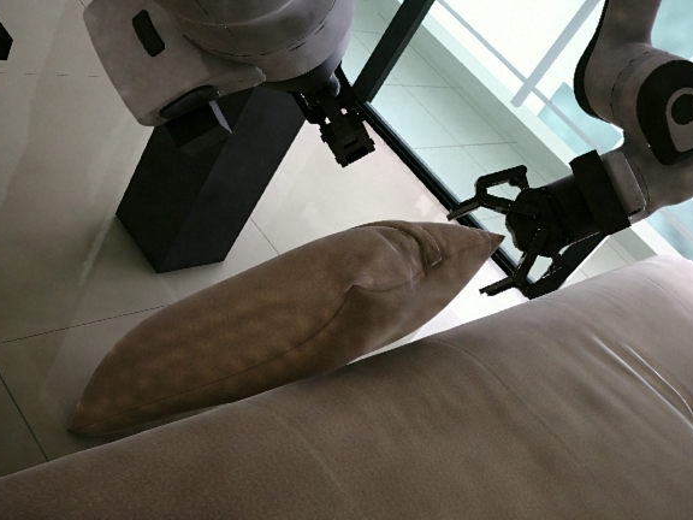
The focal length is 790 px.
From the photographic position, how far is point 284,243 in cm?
152.7

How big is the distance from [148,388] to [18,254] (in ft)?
1.352

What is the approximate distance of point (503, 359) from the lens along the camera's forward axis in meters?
0.902

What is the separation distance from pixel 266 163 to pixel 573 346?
1.796ft

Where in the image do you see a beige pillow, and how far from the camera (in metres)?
(360, 312), 0.699 metres

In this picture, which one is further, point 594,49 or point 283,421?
point 594,49

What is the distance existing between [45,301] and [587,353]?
75.2 centimetres

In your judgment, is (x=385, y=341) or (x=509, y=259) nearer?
(x=385, y=341)

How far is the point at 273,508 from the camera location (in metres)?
0.600

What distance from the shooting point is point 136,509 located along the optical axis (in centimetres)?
54.9

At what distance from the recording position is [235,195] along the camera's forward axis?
1261mm

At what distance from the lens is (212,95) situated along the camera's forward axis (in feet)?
1.274

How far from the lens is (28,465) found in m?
0.958

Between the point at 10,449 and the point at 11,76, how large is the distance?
31.14 inches

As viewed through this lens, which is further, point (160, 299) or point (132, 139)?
point (132, 139)

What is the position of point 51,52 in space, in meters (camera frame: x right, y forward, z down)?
(-0.585, 1.594, -0.411)

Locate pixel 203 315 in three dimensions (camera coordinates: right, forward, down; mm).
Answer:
(-151, 846, 59)

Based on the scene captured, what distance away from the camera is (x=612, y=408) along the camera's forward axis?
92.4 cm
